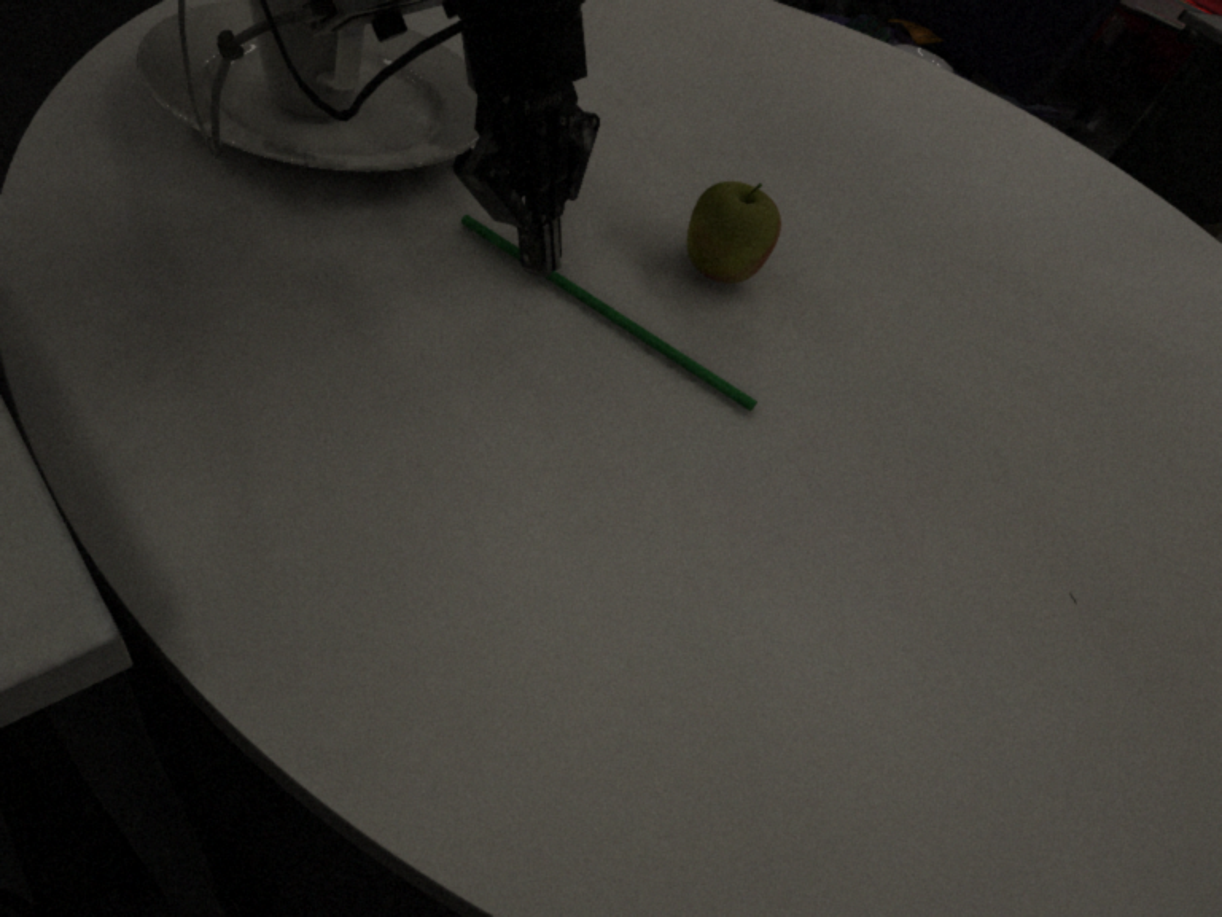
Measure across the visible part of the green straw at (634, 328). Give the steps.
Real size ≈ 16.9 cm
Endpoints: (550, 274), (754, 406)
Size in the image = √((754 − 550)² + (406 − 274)²) = 243 px
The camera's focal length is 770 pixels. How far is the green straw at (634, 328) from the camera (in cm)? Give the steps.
Distance = focal length × real size ÷ size in the image = 770 × 16.9 ÷ 243 = 53.6 cm
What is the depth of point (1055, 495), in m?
0.535
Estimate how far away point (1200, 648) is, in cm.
47.5
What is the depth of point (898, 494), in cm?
49.6
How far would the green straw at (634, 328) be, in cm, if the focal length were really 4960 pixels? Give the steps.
Distance = focal length × real size ÷ size in the image = 4960 × 16.9 ÷ 243 = 345.0 cm
